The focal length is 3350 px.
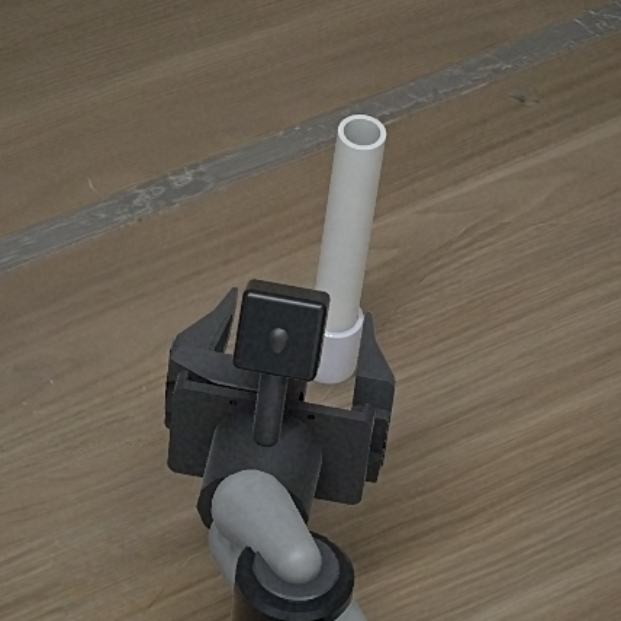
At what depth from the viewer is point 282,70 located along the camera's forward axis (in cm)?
207.9

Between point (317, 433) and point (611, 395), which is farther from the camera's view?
point (611, 395)

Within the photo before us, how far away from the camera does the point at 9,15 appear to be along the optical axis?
208.8 centimetres

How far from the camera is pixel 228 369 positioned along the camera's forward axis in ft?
5.581

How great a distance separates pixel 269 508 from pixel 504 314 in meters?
0.369

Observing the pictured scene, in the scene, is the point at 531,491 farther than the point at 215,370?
Yes

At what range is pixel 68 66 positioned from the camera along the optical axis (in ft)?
6.770

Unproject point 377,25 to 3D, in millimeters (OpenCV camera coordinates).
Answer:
(42, -179, 2113)

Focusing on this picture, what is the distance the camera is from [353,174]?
5.869 ft

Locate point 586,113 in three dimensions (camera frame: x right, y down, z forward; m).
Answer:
(0.171, -0.122, 2.079)

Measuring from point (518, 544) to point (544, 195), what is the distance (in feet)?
0.882

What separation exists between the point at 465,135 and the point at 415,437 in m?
0.244

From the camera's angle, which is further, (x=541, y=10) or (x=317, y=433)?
(x=541, y=10)

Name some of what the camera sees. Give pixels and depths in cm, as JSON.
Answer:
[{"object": "pipe", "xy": [359, 176], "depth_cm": 178.9}]

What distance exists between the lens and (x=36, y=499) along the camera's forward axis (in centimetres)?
184.0

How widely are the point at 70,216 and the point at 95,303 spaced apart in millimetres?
69

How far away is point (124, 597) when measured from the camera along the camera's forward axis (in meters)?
1.802

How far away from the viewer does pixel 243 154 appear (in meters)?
2.028
